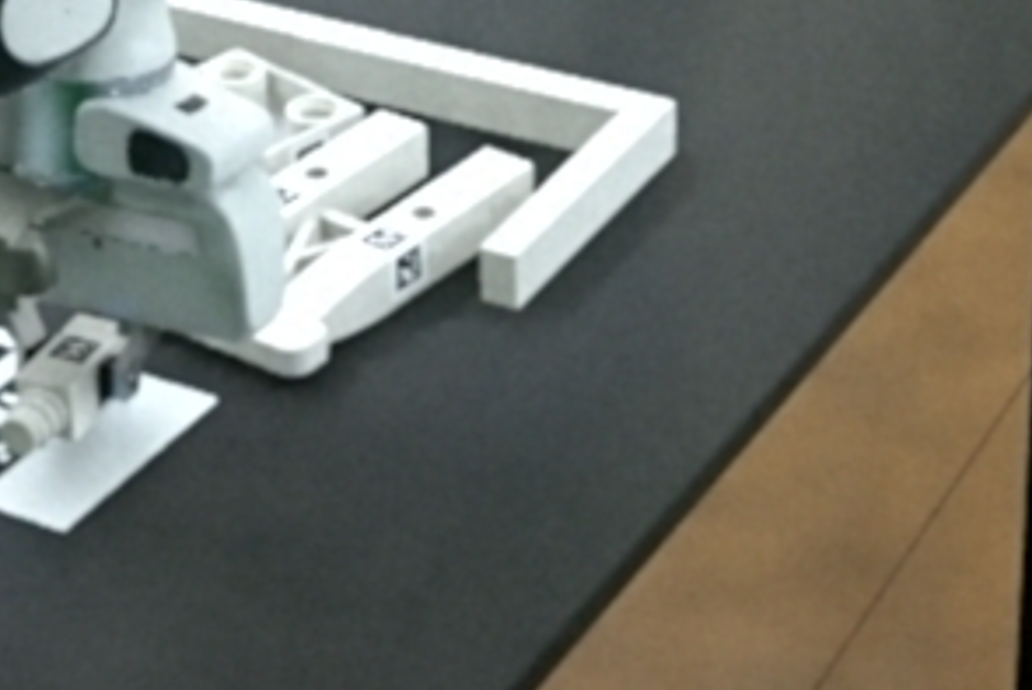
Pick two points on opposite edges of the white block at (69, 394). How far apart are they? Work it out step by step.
Actual span ≈ 4.2 cm
Endpoints: (33, 357), (95, 420)
Span in the image = √((95 - 33)² + (420 - 357)²) = 88 px
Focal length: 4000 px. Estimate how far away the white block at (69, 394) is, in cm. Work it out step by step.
Distance = focal length · actual span / span in the image = 4000 · 4.2 / 88 = 190.9 cm
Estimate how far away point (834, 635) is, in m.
2.974
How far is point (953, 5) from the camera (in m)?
2.257
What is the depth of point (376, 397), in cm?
192.0
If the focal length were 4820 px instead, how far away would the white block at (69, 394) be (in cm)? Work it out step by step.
Distance = focal length · actual span / span in the image = 4820 · 4.2 / 88 = 230.0 cm
